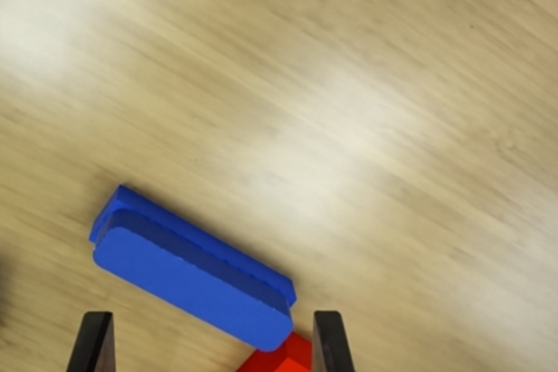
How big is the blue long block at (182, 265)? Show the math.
Real size ~ 12.9 cm
Edges: (96, 217), (292, 327)
Size in the image = sqrt((292 - 96)**2 + (327 - 217)**2) = 225 px
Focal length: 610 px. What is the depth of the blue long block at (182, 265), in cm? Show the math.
Distance = focal length * real size / size in the image = 610 * 12.9 / 225 = 35.0 cm
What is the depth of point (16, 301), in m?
0.379
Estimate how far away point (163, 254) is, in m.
0.330
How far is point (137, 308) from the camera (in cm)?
38.7
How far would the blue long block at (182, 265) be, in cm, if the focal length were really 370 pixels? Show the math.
Distance = focal length * real size / size in the image = 370 * 12.9 / 225 = 21.2 cm
